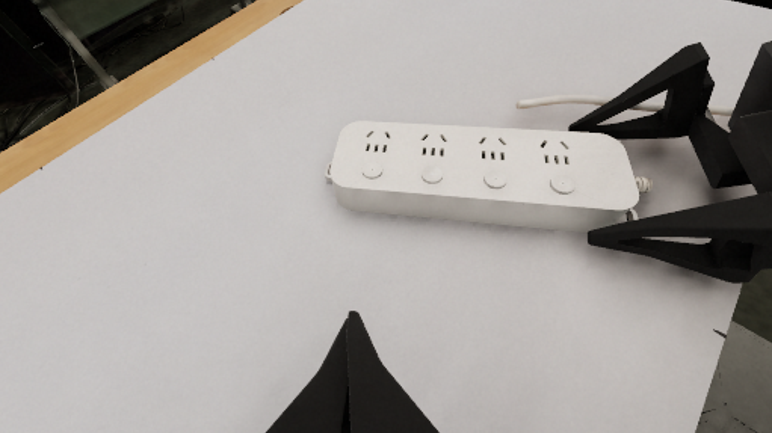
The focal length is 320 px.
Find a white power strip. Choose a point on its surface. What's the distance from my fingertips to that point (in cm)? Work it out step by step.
Where the fingertips would meet: at (352, 329), depth ≈ 11.2 cm
White power strip: at (506, 184), depth ≈ 21.6 cm
Forward = object depth - fingertip depth = 21.6 - 11.2 = 10.4 cm
Right of the fingertips ≈ 10.1 cm
Down from the fingertips ≈ -6.3 cm
Distance = sqrt(forward^2 + right^2 + down^2) = sqrt(10.4^2 + 10.1^2 + (-6.3)^2) = 15.8 cm
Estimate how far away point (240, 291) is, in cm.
22.7
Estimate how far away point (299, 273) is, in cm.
23.0
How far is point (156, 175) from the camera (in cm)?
29.0
